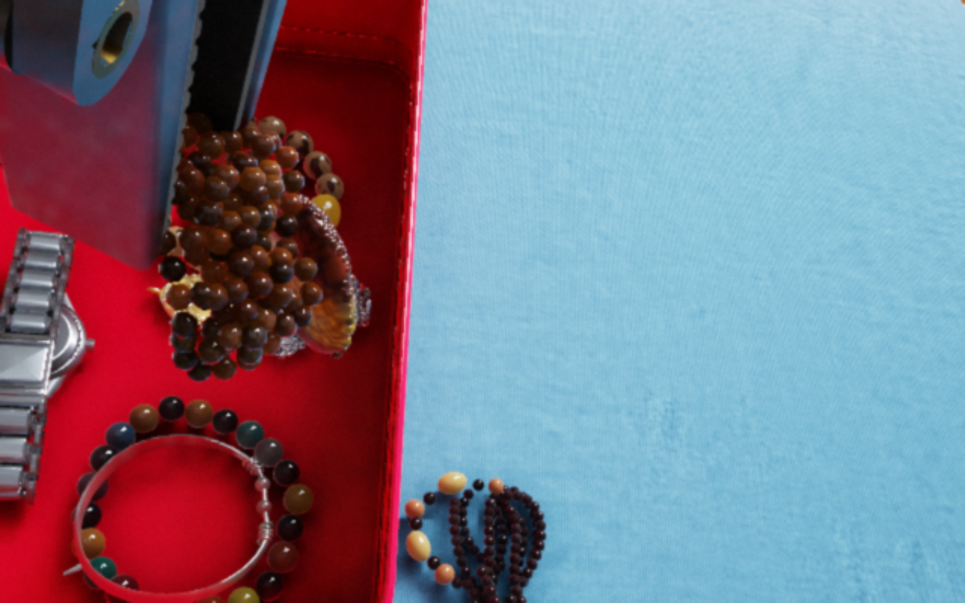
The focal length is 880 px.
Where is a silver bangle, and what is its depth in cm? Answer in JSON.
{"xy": [113, 463], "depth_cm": 24.2}
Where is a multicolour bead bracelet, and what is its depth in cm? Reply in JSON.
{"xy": [143, 416], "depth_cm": 25.3}
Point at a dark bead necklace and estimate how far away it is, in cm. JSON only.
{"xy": [421, 543], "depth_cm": 24.7}
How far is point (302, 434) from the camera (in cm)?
26.7
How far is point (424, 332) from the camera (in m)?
0.295
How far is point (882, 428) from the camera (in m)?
0.299
